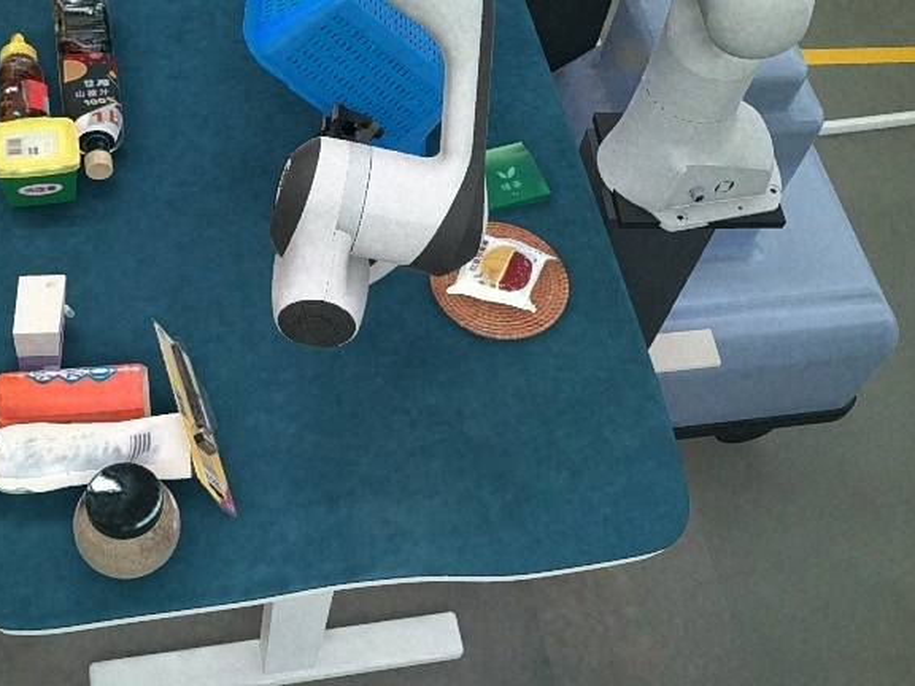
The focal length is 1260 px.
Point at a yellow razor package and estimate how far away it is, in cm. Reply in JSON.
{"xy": [200, 420], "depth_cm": 118.5}
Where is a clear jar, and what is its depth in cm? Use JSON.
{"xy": [121, 558], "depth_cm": 110.8}
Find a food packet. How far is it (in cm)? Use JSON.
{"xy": [521, 265], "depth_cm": 137.9}
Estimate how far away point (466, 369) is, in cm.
133.4
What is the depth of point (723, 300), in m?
1.90
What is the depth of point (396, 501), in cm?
124.0
